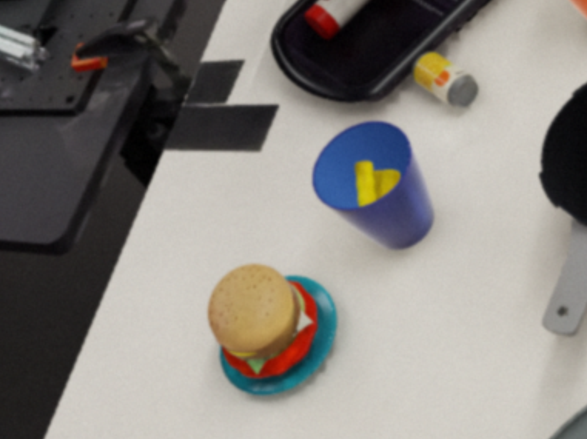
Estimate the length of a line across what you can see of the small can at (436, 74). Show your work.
Actual size ~ 5.6 cm
Endpoints: (416, 60), (474, 99)
Size in the image = sqrt((474 - 416)**2 + (99 - 60)**2) = 70 px
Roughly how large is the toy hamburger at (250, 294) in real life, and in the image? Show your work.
Actual size ~ 6.6 cm
Endpoints: (250, 263), (250, 351)
Size in the image = 351 - 263 = 88 px
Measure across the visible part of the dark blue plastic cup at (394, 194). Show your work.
Actual size ~ 9.9 cm
Endpoints: (331, 138), (431, 227)
Size in the image = sqrt((431 - 331)**2 + (227 - 138)**2) = 134 px
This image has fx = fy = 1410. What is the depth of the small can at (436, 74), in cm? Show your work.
Distance = focal length * actual size / size in the image = 1410 * 5.6 / 70 = 112.8 cm
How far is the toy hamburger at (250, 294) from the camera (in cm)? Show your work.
Distance = focal length * actual size / size in the image = 1410 * 6.6 / 88 = 105.8 cm
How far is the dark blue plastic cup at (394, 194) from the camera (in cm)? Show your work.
Distance = focal length * actual size / size in the image = 1410 * 9.9 / 134 = 104.2 cm
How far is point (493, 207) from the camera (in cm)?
103.7
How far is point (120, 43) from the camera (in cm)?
129.3
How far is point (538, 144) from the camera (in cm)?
105.0
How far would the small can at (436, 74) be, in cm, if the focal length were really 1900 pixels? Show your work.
Distance = focal length * actual size / size in the image = 1900 * 5.6 / 70 = 152.0 cm
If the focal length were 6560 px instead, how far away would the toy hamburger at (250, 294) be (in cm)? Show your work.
Distance = focal length * actual size / size in the image = 6560 * 6.6 / 88 = 492.0 cm
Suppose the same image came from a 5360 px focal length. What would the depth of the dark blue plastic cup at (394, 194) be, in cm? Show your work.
Distance = focal length * actual size / size in the image = 5360 * 9.9 / 134 = 396.0 cm
